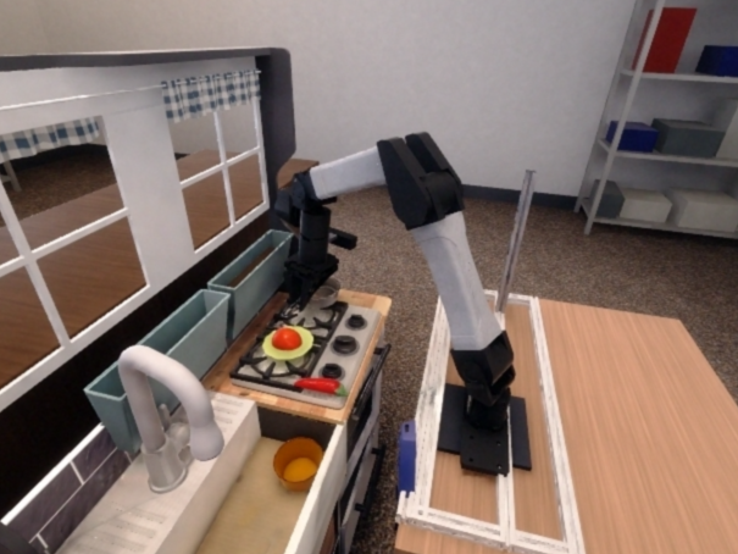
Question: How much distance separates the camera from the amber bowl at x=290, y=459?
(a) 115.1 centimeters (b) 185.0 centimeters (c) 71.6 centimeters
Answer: c

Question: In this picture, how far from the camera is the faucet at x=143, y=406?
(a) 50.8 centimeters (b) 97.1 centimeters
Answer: a

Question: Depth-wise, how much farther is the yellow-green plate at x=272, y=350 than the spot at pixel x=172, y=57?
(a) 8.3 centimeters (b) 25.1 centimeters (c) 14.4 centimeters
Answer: b

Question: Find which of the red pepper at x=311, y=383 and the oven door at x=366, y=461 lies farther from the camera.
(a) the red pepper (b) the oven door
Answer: b

